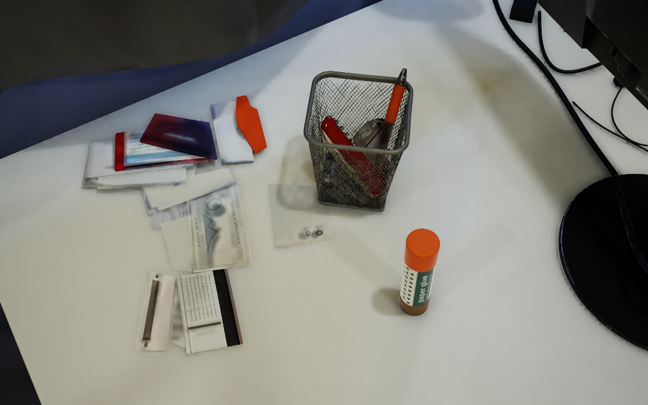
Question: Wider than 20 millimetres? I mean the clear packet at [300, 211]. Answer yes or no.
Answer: Yes

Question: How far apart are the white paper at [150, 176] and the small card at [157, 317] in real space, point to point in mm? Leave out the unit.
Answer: 167

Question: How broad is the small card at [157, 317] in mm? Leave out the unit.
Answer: 29

